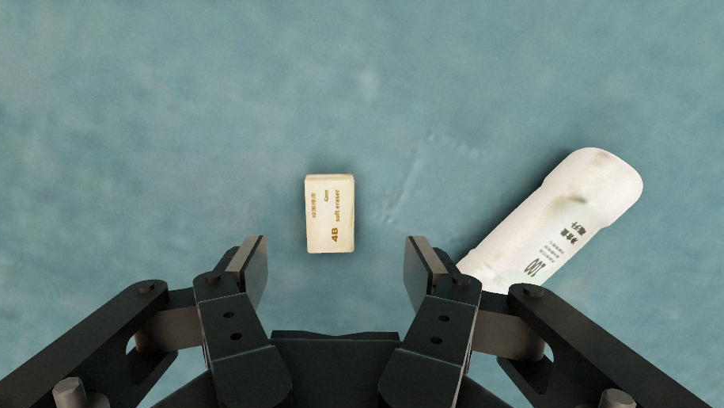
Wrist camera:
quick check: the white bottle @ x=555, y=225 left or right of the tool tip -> Right
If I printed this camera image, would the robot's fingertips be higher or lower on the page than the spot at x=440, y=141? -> Lower
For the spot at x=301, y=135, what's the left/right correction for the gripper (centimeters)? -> Left 1.9 cm
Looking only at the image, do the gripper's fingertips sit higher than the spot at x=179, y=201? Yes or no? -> No
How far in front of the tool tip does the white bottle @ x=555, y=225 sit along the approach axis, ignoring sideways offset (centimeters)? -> 3.4 cm
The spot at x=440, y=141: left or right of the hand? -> Right
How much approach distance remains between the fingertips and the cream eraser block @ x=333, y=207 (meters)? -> 0.055 m
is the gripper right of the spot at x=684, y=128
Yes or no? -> No
